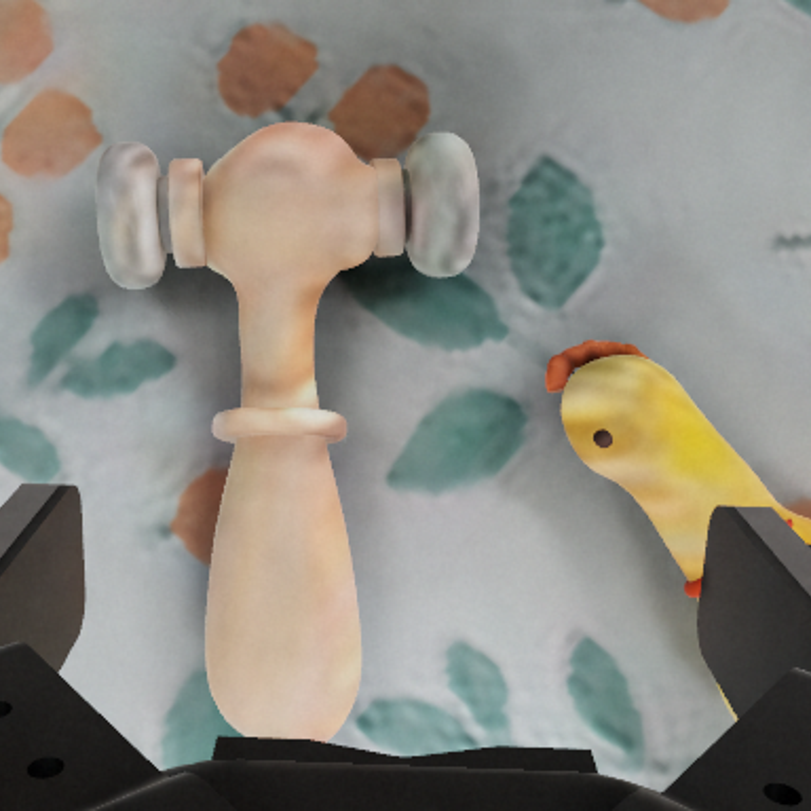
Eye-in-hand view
Q1. Please estimate the fingertips' distance from the light orange toy hammer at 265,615. Answer in inches. Roughly is fine. Just the number.
A1. 2

Q2. My fingers vs the spot at 797,444: how far apart, left to right (inches)? Roughly is fine.
A2. right: 4

Q3. How far is the spot at 328,148 beyond where the jaws currently end, along the gripper axis (inches)? Roughly is fine. Just the number.
A3. 3

Q4. How far ahead of the fingertips, along the gripper's axis, is the spot at 797,444 (inches)? Roughly is fine. Just the number.
A4. 3

